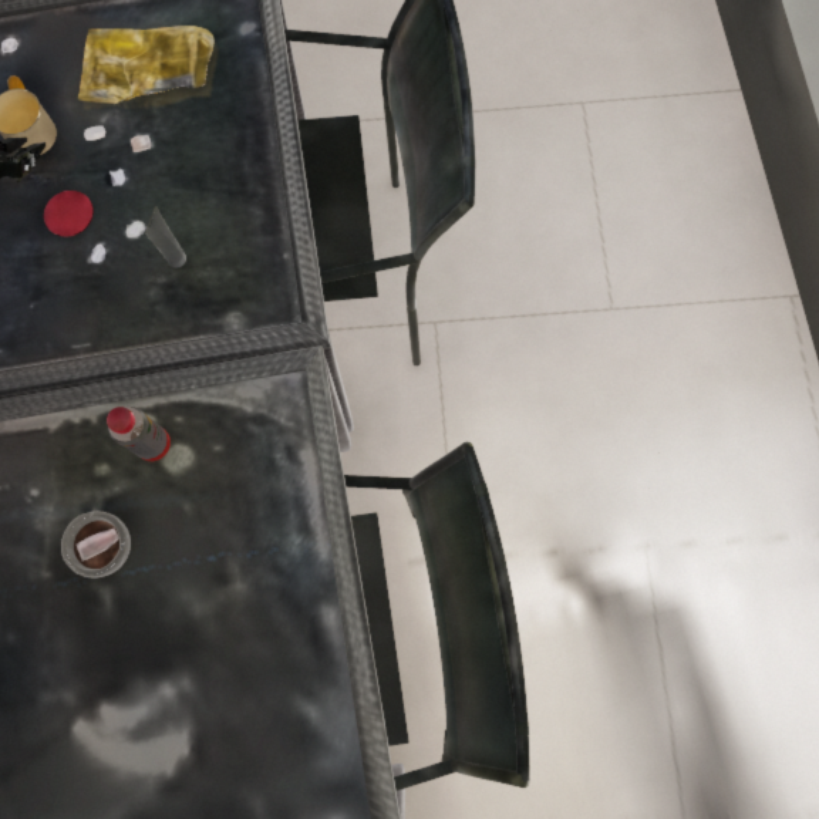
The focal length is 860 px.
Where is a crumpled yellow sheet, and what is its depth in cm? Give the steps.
Location: (165, 61)
Opposite edges: (82, 66), (207, 62)
Apparent size = sqrt((207 - 82)^2 + (66 - 62)^2) = 125 px
Real size ≈ 24.1 cm
Distance from the camera = focal length * real size / apparent size = 860 * 24.1 / 125 = 165.8 cm
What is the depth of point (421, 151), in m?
1.611
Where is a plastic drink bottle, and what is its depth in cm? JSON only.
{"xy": [152, 447], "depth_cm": 136.0}
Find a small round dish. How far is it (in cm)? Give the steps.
Location: (120, 553)
Opposite edges: (71, 569), (119, 520)
Apparent size = sqrt((119 - 71)^2 + (569 - 520)^2) = 69 px
Real size ≈ 10.6 cm
Distance from the camera = focal length * real size / apparent size = 860 * 10.6 / 69 = 132.1 cm
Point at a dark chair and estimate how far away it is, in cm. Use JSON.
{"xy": [434, 103], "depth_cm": 156.6}
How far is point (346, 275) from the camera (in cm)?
156.8
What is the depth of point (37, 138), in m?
1.544
